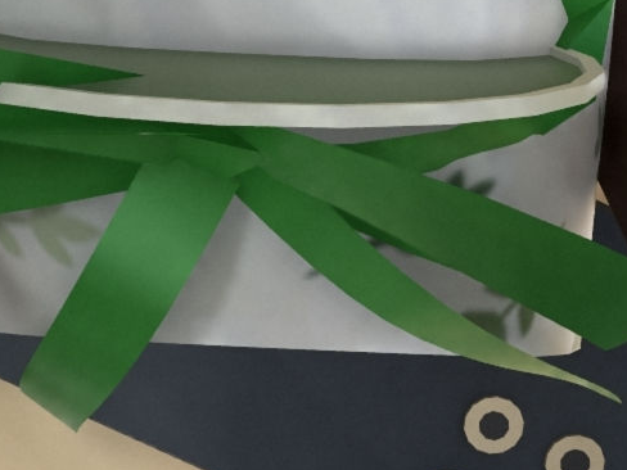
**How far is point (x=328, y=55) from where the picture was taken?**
~5.2 centimetres.

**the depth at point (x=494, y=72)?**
~5.0 centimetres.

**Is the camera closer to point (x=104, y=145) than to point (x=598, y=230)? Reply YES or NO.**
YES.

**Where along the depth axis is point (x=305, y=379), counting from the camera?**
~16.6 centimetres.

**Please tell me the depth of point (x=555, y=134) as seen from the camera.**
~6.0 centimetres.

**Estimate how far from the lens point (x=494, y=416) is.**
~16.5 centimetres.

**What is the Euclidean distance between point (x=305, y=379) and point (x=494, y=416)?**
~4.0 centimetres.

